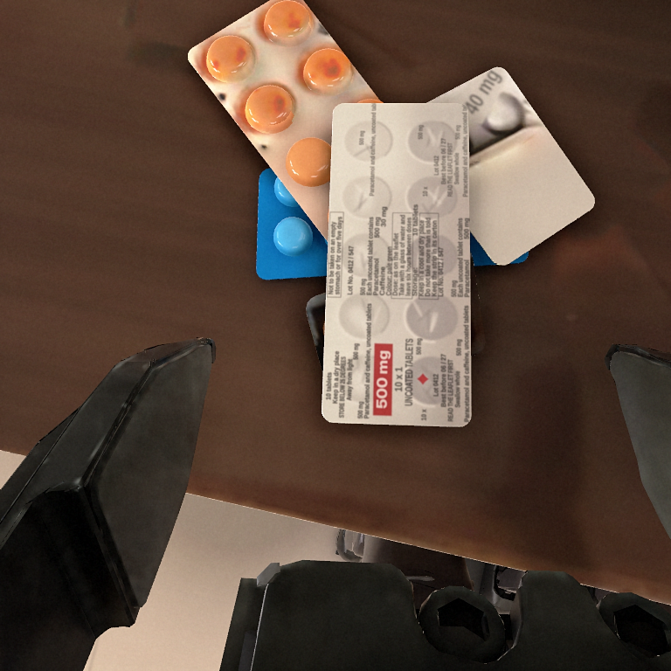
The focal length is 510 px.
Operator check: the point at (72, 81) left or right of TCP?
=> Left
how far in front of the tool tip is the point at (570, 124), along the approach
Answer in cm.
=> Around 10.6 cm
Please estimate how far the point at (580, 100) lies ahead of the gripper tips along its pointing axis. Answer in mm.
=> Around 112 mm
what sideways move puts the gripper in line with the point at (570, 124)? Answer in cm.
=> 6.2 cm right
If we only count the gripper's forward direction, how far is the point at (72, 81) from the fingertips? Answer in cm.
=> Around 10.9 cm
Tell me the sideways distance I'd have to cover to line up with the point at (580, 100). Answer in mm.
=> 66 mm right
